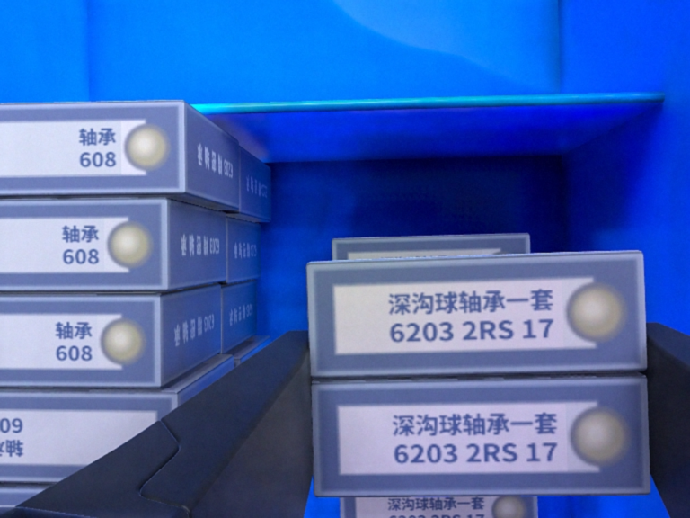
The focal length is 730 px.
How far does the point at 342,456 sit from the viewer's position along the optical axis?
3.91 inches

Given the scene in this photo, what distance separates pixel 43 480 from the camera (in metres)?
0.12

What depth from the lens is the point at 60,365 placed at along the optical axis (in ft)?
0.41

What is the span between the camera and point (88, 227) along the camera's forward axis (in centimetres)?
12.4

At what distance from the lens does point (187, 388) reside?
5.08 inches

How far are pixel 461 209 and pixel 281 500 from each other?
138 mm

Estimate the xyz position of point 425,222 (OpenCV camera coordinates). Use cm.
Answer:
(2.3, -1.1, 21.2)

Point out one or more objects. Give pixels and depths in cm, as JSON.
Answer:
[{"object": "small grey box", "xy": [367, 304], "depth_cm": 9.9}]

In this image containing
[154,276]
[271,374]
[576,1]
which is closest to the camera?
[271,374]

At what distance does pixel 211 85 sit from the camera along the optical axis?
21.5 centimetres

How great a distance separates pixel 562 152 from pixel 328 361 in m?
0.13

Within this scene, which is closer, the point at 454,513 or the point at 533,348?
the point at 533,348

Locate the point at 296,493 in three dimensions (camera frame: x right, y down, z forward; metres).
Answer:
(-0.006, 0.029, 0.092)

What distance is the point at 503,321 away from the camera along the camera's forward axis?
0.320 feet

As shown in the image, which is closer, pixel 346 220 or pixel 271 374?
pixel 271 374

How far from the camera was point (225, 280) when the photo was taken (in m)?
0.17

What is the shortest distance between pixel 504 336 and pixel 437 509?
8.3 cm

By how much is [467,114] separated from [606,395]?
0.07 m
